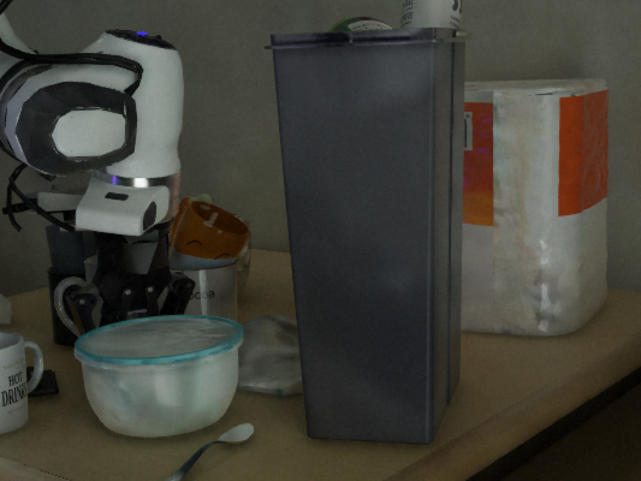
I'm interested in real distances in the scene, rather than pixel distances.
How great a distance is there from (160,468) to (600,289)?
2.232 feet

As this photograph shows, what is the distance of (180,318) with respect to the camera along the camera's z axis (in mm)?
1080

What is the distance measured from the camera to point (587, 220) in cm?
127.9

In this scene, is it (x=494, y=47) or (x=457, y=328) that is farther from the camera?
(x=494, y=47)

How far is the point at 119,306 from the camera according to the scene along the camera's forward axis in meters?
1.08

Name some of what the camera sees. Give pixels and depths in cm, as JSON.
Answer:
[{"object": "gray bin", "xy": [342, 125], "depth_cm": 88.2}, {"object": "orange cup", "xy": [202, 227], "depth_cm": 128.8}, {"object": "metal utensil", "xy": [242, 435], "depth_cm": 95.6}, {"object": "round container", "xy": [131, 395], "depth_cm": 94.3}]

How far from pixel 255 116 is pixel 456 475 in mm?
1096

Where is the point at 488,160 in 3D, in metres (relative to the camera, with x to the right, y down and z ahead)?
(0.197, -0.094, 1.243)

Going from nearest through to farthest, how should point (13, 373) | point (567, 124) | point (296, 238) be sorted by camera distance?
point (296, 238)
point (13, 373)
point (567, 124)

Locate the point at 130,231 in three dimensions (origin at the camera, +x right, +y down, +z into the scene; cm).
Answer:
(-17.6, -0.8, 98.9)

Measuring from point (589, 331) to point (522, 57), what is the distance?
461 millimetres

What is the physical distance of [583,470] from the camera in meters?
1.02

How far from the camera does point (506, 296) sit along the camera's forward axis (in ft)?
4.13

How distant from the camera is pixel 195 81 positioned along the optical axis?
1963 millimetres

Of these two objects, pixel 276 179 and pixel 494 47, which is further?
pixel 276 179

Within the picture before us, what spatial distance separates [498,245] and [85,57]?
21.28 inches

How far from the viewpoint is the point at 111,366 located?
3.072 ft

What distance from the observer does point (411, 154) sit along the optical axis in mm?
872
